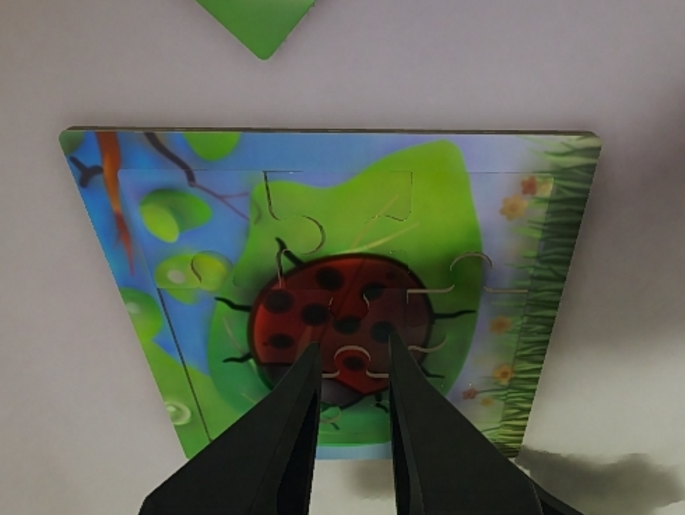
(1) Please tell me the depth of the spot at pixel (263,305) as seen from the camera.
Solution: approx. 16.8cm
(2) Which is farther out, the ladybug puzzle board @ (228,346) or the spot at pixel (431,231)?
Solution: the ladybug puzzle board @ (228,346)
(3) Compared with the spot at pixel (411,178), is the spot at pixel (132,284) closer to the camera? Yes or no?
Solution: no
